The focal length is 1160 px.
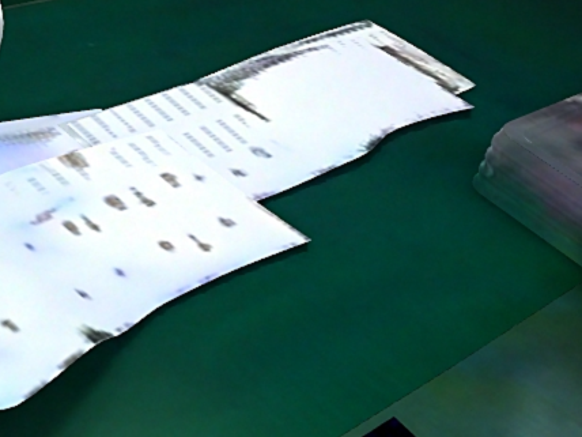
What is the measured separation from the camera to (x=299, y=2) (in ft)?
3.21

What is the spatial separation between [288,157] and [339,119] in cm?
7.2

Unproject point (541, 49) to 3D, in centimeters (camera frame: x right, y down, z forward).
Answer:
(22.5, -15.1, 105.3)

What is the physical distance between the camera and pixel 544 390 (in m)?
0.69

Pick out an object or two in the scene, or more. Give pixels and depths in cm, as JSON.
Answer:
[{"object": "plastic trays", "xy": [562, 213], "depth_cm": 79.8}, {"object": "plastic tray", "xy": [545, 127], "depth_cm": 84.3}]

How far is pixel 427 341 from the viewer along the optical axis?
0.69 m

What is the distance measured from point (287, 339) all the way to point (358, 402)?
5.3cm

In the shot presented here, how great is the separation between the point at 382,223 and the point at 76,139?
20.6 cm

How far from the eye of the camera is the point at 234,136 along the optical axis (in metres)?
0.78

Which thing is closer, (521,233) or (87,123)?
(87,123)

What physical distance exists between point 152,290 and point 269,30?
13.63 inches

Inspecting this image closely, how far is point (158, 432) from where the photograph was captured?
1.872 ft

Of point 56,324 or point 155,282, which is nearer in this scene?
point 56,324

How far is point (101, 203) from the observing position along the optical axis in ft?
2.23

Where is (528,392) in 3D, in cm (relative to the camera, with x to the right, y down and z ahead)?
(13.7, 10.0, 68.4)

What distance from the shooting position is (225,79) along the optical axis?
82.9 cm

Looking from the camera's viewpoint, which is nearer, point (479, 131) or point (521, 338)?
point (521, 338)

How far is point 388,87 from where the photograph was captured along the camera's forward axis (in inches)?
35.26
